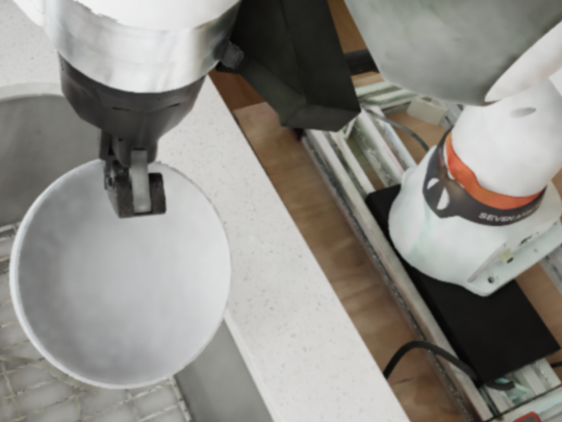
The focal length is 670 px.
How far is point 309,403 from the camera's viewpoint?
0.546 meters

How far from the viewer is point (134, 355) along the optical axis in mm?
484

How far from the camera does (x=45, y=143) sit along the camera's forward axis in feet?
2.484

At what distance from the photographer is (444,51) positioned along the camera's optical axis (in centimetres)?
21.4

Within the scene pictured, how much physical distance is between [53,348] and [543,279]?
0.647 m

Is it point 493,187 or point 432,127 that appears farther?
point 432,127

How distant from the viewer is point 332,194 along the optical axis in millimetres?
888

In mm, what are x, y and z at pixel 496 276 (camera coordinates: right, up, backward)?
(254, -77, -790)

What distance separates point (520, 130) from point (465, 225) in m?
0.140

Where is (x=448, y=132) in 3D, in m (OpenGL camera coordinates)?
(0.179, 0.084, -0.720)

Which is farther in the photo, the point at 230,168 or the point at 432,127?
the point at 432,127

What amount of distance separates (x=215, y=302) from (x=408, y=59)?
1.017 ft

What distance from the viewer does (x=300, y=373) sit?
559 millimetres

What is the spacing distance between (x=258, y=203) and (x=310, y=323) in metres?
0.130

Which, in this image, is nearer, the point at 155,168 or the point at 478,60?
the point at 478,60

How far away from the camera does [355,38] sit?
7.194ft

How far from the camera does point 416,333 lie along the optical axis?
0.786m
